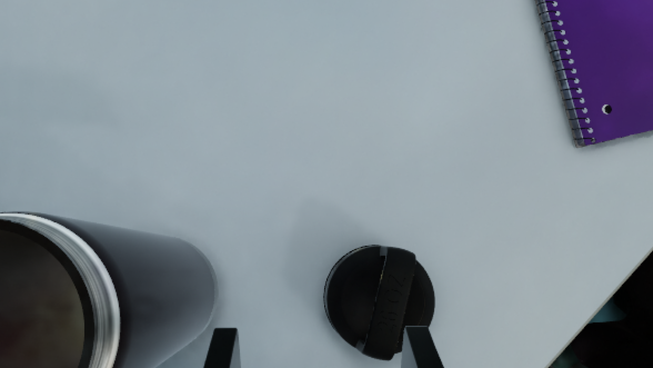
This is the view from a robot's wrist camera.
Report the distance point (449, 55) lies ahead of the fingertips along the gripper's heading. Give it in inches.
about 11in

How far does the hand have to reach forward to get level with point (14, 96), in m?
about 0.26m

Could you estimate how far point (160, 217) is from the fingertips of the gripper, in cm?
about 25cm

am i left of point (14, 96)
no

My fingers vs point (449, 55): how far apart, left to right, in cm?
right by 11cm

